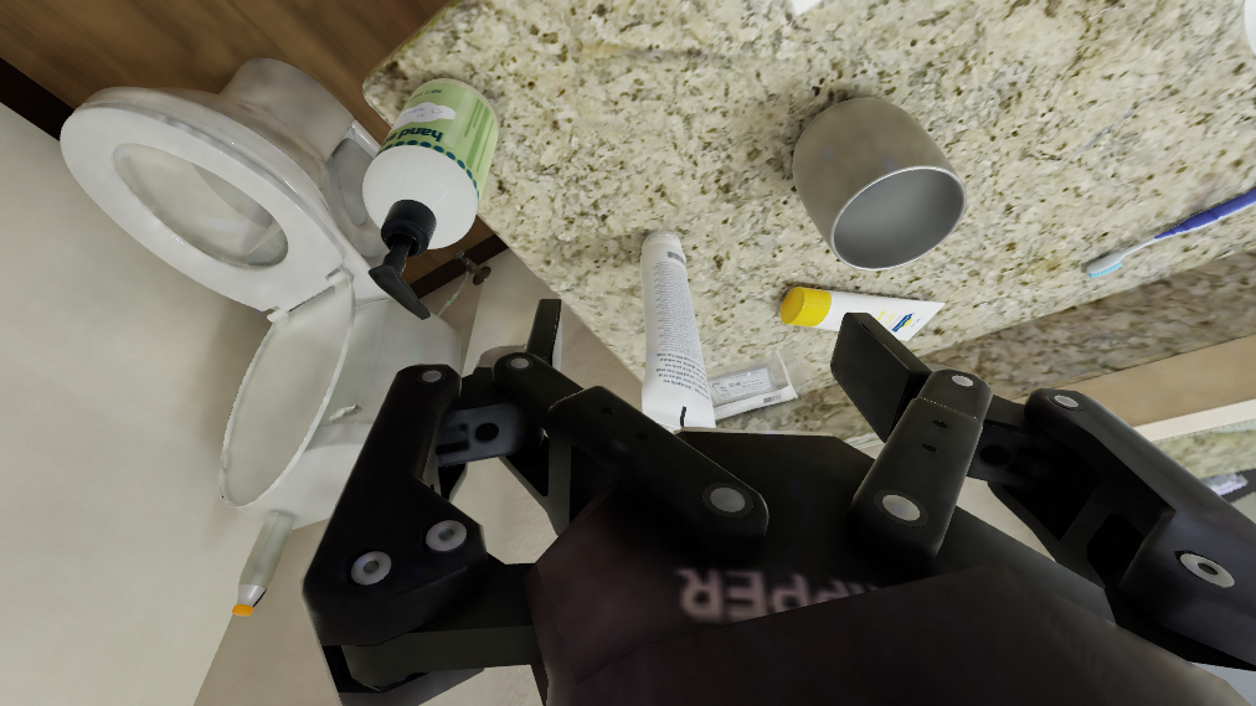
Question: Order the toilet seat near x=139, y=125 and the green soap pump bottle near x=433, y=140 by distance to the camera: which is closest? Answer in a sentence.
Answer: Out of the toilet seat near x=139, y=125 and the green soap pump bottle near x=433, y=140, closest to the camera is the green soap pump bottle.

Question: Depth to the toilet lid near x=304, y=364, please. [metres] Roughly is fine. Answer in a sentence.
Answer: Relative to the camera, the toilet lid near x=304, y=364 sits at a depth of 0.98 m.

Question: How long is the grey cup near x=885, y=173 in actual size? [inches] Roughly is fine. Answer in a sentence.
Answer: End to end, the grey cup near x=885, y=173 spans about 5 in.

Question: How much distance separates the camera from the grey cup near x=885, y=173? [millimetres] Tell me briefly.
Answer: The grey cup near x=885, y=173 sits 302 mm from the camera.

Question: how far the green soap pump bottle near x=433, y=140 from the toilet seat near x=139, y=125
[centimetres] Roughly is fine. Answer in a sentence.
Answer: Going straight from the green soap pump bottle near x=433, y=140 to the toilet seat near x=139, y=125 covers 84 cm.

